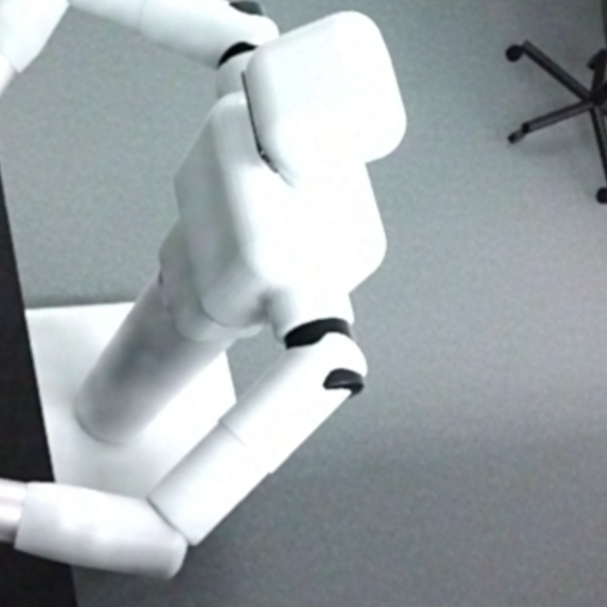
How far back from the lens is the spot at pixel [227, 578] (feet)? Answer: The depth is 7 ft.
Check if the spot at pixel [425, 549] is closer to camera than the spot at pixel [360, 24]. Yes or no? Answer: No
Guess how far the spot at pixel [140, 547] is from the lens. I need it in feet. Answer: I'd say 4 ft.
